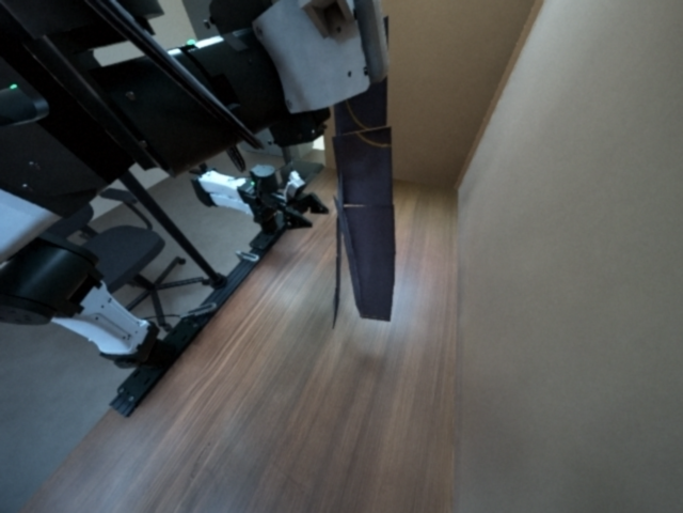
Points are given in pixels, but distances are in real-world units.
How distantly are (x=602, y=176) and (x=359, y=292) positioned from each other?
370 millimetres

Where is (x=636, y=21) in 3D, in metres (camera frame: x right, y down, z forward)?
(0.370, -0.294, 0.255)

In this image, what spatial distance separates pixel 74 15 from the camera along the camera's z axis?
82 millimetres

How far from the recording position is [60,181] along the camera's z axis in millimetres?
121

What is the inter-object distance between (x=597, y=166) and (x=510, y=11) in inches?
27.54

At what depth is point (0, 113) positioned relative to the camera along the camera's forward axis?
0.328 feet

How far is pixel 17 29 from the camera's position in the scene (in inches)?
3.52

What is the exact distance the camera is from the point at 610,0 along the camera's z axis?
309 mm

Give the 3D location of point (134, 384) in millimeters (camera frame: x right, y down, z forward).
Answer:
(-500, 309, 493)

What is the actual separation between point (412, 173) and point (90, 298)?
1.138 meters

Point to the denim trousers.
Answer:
(371, 170)

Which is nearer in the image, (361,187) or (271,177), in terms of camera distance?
(361,187)

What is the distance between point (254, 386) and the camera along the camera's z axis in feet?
1.644

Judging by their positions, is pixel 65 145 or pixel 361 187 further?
pixel 361 187

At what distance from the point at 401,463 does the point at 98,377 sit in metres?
1.757

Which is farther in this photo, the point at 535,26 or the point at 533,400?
the point at 535,26

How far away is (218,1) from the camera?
0.473 ft

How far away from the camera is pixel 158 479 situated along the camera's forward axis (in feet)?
1.330
